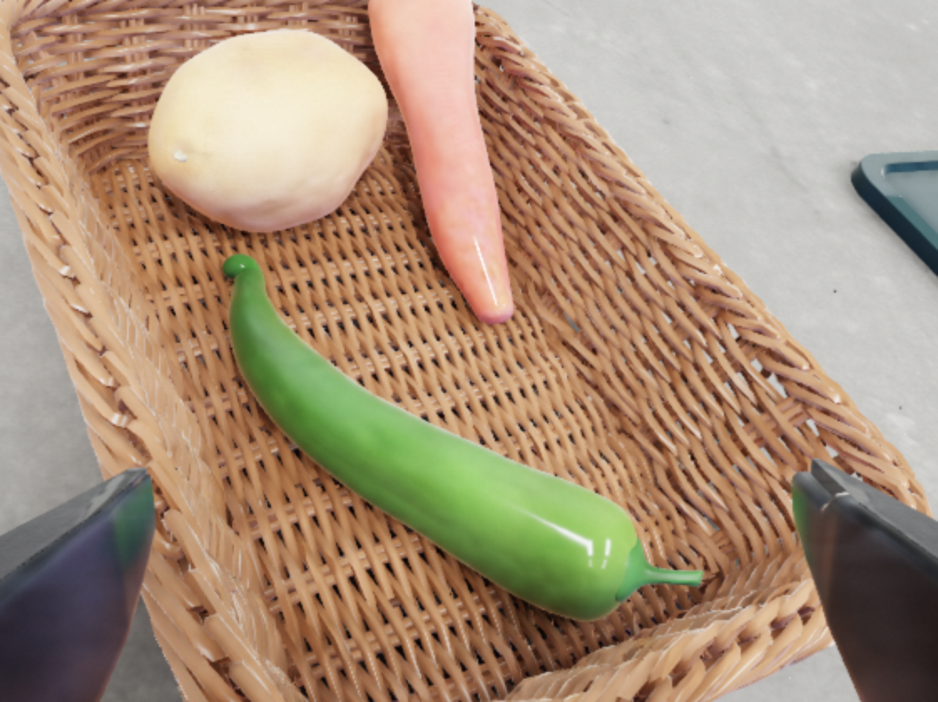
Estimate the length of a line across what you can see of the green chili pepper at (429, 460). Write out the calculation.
Actual span ~ 13.2 cm
Edges: (229, 325), (630, 596)
Span in pixels = sqrt((630 - 229)**2 + (596 - 325)**2) = 484 px
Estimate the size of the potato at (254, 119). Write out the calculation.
Actual span ~ 6.4 cm
Edges: (180, 68), (353, 187)
Span in pixels = sqrt((353 - 180)**2 + (187 - 68)**2) = 210 px
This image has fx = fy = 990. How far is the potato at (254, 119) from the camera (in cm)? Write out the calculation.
Distance from the camera = focal length * actual span / span in pixels = 990 * 6.4 / 210 = 30.2 cm
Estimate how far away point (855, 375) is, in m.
0.394
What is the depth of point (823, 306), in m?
0.421
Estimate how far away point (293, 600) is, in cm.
24.9
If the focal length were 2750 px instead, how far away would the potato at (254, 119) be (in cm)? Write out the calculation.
Distance from the camera = focal length * actual span / span in pixels = 2750 * 6.4 / 210 = 83.8 cm
